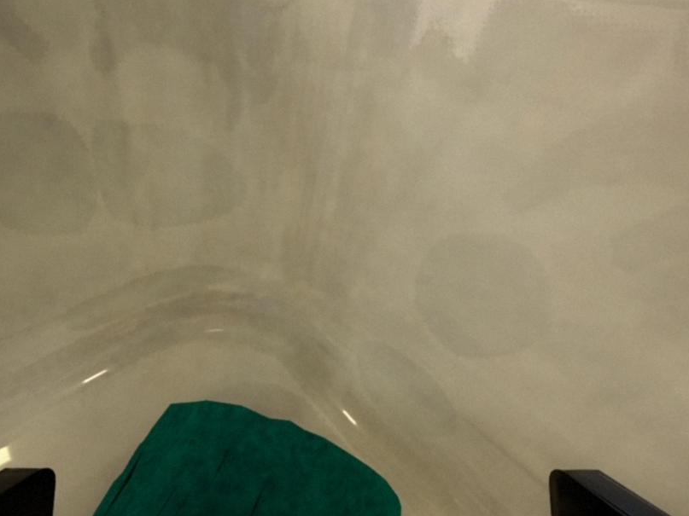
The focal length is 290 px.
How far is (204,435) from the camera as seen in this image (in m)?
0.07

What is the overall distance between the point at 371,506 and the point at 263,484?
0.03m

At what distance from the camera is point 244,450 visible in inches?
2.58

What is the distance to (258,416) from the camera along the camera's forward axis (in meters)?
0.07

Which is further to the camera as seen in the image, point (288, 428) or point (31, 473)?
point (288, 428)

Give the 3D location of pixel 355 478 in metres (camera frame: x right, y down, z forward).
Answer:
(0.001, 0.068, 0.073)

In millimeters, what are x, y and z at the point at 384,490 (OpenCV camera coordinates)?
(10, 77, 79)

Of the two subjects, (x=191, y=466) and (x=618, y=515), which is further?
(x=191, y=466)

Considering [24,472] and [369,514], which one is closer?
[24,472]

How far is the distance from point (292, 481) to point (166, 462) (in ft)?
0.11

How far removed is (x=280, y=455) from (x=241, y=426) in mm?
13

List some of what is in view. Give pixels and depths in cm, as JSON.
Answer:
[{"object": "green scrubber", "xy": [207, 488], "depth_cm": 5.8}]

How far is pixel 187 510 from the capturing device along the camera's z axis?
5.4cm

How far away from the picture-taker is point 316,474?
0.222ft

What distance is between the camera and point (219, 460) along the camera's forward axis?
0.06 metres

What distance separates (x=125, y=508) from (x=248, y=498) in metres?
0.03

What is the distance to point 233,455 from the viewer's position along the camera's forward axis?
0.211ft

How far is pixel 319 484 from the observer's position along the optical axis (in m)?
0.07
